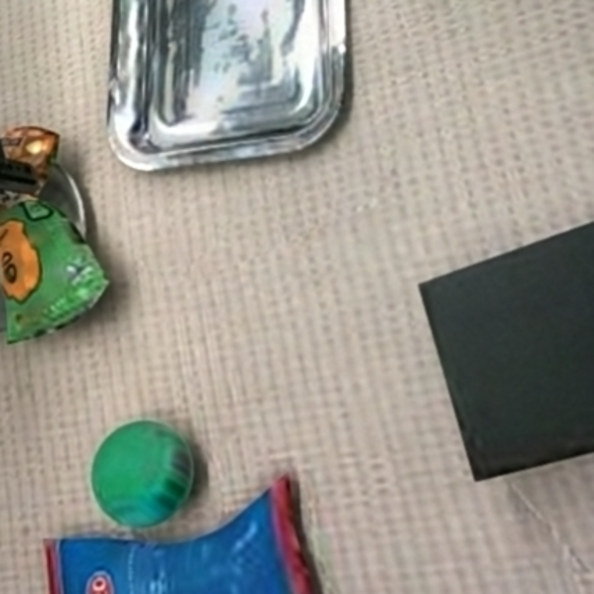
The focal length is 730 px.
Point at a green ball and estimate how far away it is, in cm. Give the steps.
Position in the image: (161, 471)
Edge pixels: (90, 473), (192, 473)
Size in the image = 192 − 90 = 102 px
Real size ≈ 6.5 cm
Distance = focal length × real size / size in the image = 730 × 6.5 / 102 = 46.5 cm
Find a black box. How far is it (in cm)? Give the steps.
Position in the image: (553, 369)
Edge pixels: (511, 251), (580, 456)
Size in the image = √((580 − 511)² + (456 − 251)²) = 216 px
Real size ≈ 10.1 cm
Distance = focal length × real size / size in the image = 730 × 10.1 / 216 = 34.1 cm
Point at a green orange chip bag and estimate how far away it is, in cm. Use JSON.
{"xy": [45, 293], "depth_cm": 51.9}
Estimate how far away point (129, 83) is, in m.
0.58
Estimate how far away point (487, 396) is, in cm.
36.0
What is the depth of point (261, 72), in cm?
55.0
